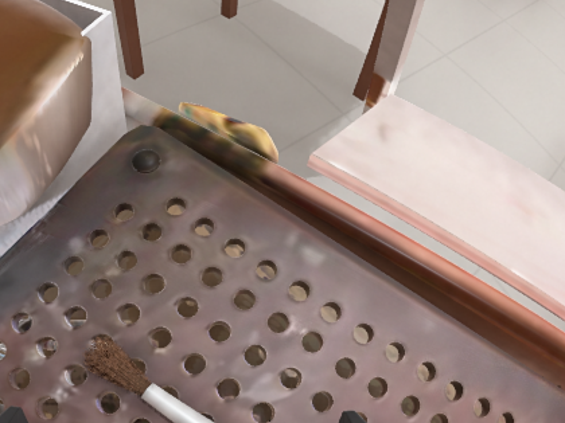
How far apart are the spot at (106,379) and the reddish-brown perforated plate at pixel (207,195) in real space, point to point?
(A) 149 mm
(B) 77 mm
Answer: (B)
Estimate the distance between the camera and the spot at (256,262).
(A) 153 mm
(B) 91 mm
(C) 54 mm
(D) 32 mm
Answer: (A)
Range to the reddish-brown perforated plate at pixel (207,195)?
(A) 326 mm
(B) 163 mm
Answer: (B)
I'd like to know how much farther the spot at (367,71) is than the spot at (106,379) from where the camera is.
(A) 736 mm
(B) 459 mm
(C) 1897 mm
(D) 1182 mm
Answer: (D)
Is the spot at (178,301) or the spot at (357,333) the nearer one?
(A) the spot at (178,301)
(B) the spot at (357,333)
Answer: (A)
